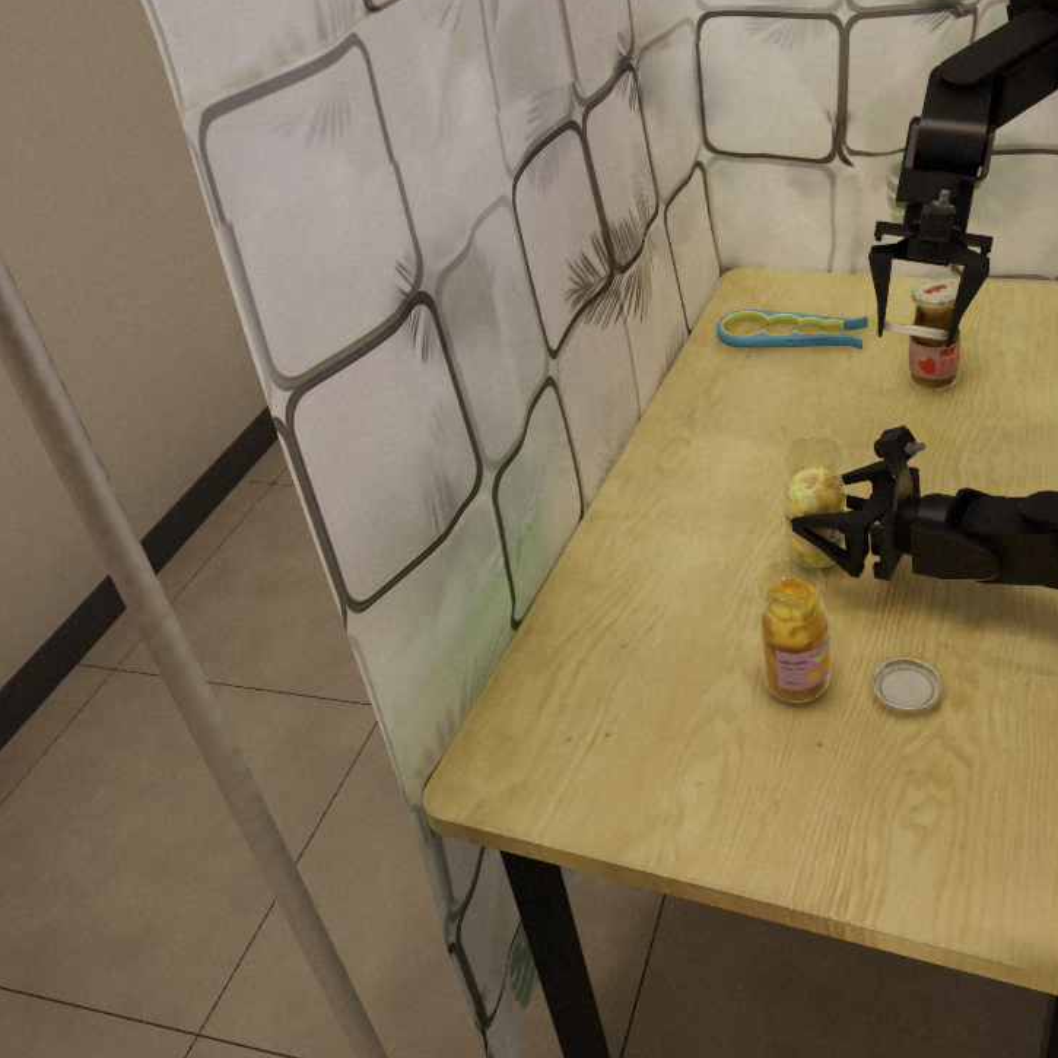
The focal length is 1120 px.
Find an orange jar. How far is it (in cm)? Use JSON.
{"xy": [798, 676], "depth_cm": 96.5}
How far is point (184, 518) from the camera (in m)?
2.524
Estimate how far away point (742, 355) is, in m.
1.492
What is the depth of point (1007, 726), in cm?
94.5
